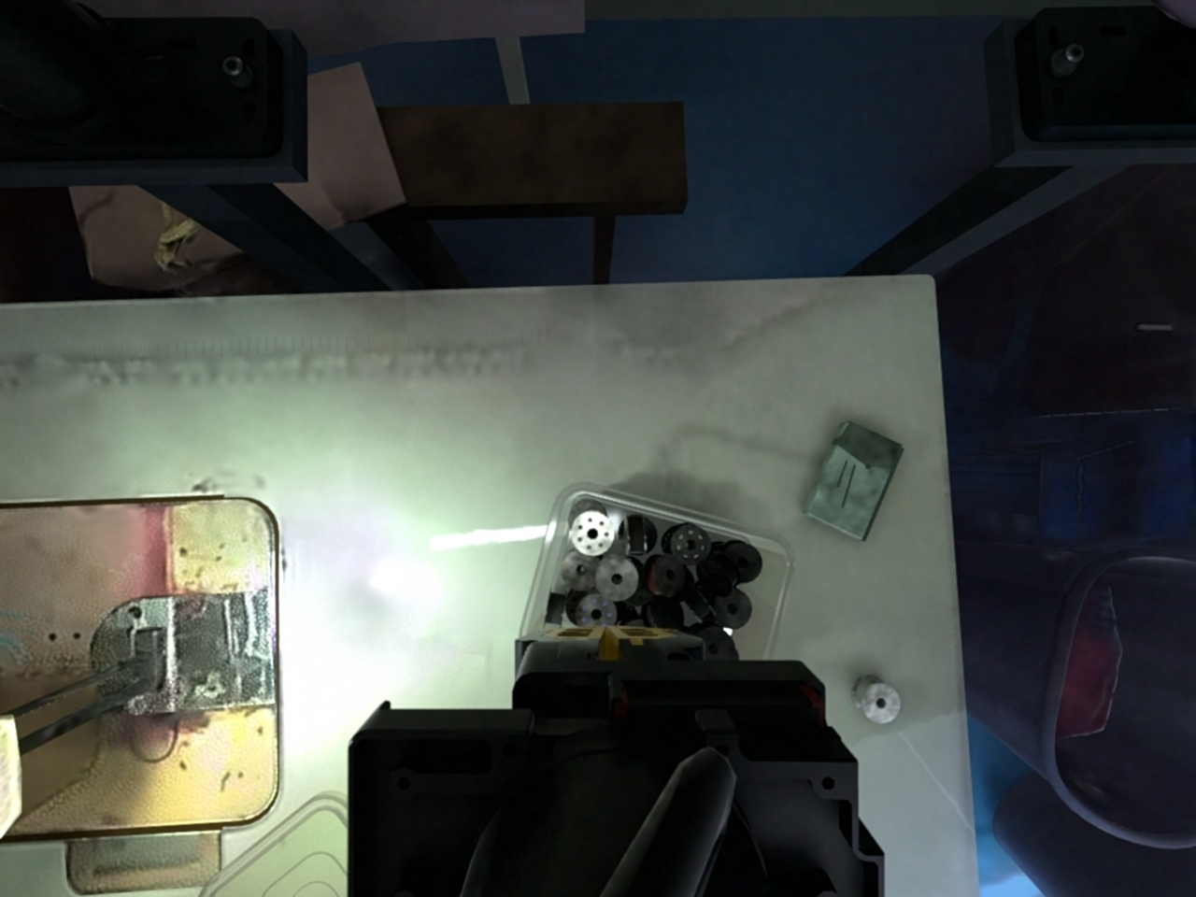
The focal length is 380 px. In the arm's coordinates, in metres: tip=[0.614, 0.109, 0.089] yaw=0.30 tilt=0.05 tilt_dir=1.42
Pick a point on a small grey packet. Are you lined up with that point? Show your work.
Small grey packet: at (848, 469)
Spot straight below the gripper: (603, 619)
Gap right in the picture ≈ 0.138 m
Gap up in the picture ≈ 0.077 m
Picture right, in the arm's axes = (cos(yaw), sin(yaw)) = (cos(0.30), sin(0.30)) = (0.955, 0.296)
Picture up, in the arm's axes = (-sin(yaw), cos(yaw)) = (-0.296, 0.955)
Move = gap right × picture right + gap up × picture up = 0.138 × (0.955, 0.296) + 0.077 × (-0.296, 0.955) = (0.109, 0.114) m
New position = tip + move = (0.614, 0.109) + (0.109, 0.114) = (0.723, 0.223) m
Distance to move = √(0.109² + 0.114²) = 0.158 m
Lined up (within 0.02 m)? 0.158 ≥ 0.02, so no
